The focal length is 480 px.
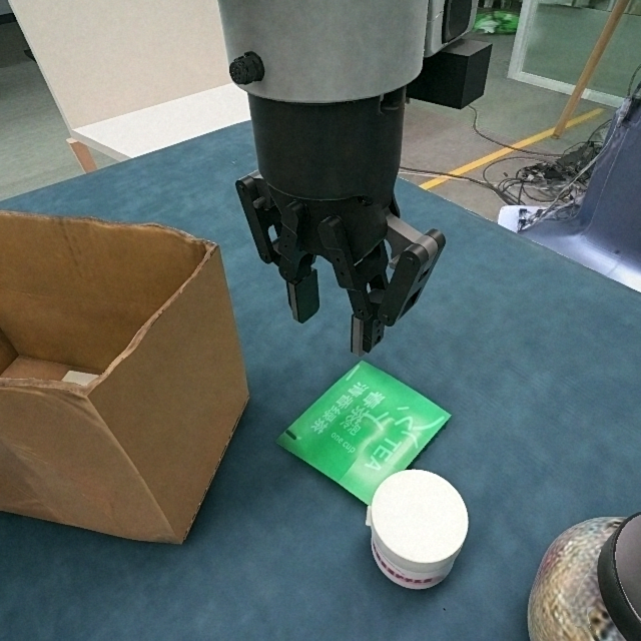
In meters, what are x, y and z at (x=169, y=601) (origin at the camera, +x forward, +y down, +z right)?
(0.289, 0.168, -0.090)

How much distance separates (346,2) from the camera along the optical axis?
0.17 meters

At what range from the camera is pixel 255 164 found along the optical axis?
70.4 cm

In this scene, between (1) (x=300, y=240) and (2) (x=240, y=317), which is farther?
(2) (x=240, y=317)

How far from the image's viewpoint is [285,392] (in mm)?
399

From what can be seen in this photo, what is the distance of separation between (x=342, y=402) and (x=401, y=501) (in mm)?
113

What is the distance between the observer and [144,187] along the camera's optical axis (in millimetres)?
669

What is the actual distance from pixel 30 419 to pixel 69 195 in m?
0.53

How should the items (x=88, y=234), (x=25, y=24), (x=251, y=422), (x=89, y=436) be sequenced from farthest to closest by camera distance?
1. (x=25, y=24)
2. (x=251, y=422)
3. (x=88, y=234)
4. (x=89, y=436)

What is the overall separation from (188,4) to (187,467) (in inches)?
73.62

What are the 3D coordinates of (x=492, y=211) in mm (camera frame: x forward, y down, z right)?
(1966, -441, 698)

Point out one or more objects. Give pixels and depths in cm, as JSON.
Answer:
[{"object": "green tea packet", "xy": [373, 410], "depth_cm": 36.5}]

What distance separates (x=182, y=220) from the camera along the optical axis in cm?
60.1

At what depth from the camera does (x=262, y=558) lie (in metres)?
0.30

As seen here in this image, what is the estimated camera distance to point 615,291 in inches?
18.44

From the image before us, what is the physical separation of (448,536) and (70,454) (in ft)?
0.67

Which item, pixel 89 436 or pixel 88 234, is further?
pixel 88 234

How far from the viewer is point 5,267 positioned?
1.181ft
